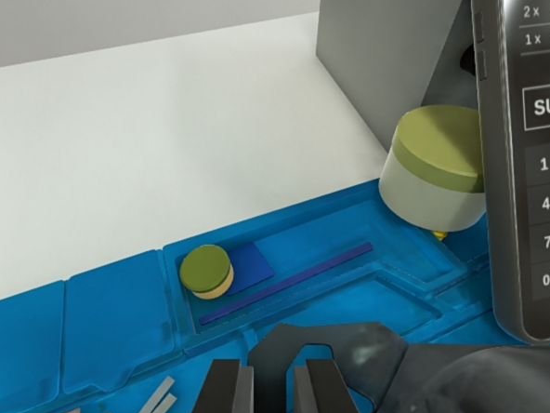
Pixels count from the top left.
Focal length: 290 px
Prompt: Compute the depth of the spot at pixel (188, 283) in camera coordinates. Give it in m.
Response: 0.126 meters or so.

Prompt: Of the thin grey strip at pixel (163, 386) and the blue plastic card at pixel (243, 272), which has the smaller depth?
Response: The thin grey strip is nearer the lens.

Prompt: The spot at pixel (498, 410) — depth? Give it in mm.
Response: That's 70 millimeters.

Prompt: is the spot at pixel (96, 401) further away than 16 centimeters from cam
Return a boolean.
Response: False

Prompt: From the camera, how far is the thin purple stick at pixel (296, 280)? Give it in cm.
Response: I'd estimate 13.9 centimeters.

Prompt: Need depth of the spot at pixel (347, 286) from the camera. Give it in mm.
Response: About 134 millimeters from the camera.

